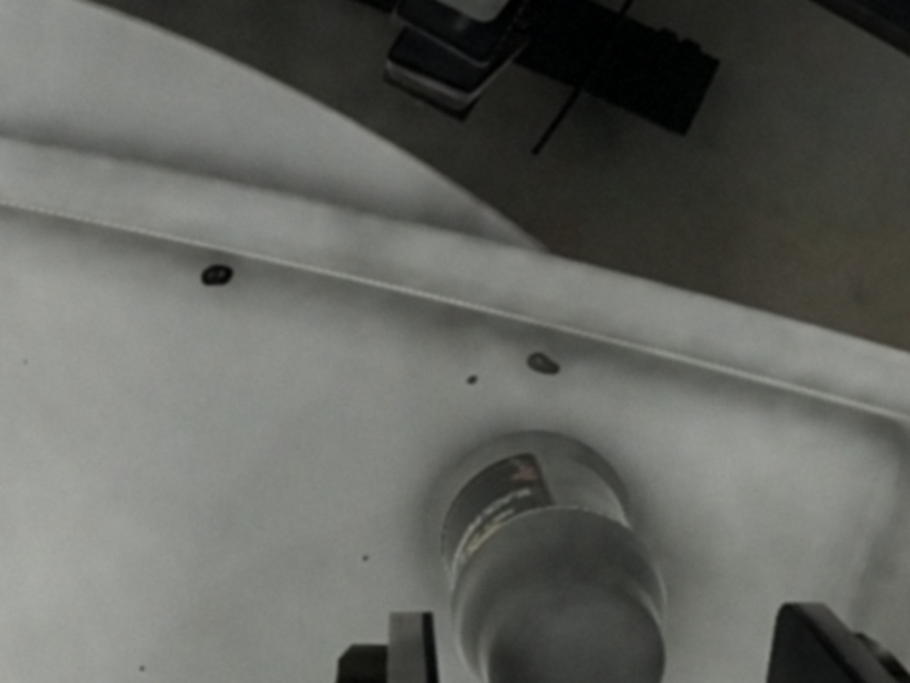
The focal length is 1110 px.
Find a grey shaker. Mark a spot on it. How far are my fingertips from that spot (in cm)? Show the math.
Where the fingertips would meet: pixel (601, 661), depth ≈ 16.8 cm
Grey shaker: pixel (574, 492), depth ≈ 20.4 cm
Ahead = object depth - fingertip depth = 20.4 - 16.8 = 3.6 cm
Right of the fingertips ≈ 0.1 cm
Down from the fingertips ≈ -2.5 cm
Total distance = sqrt(ahead^2 + right^2 + down^2) = sqrt(3.6^2 + 0.1^2 + (-2.5)^2) = 4.4 cm
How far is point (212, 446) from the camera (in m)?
0.234
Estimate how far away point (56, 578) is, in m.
0.242
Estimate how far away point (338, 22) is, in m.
0.898
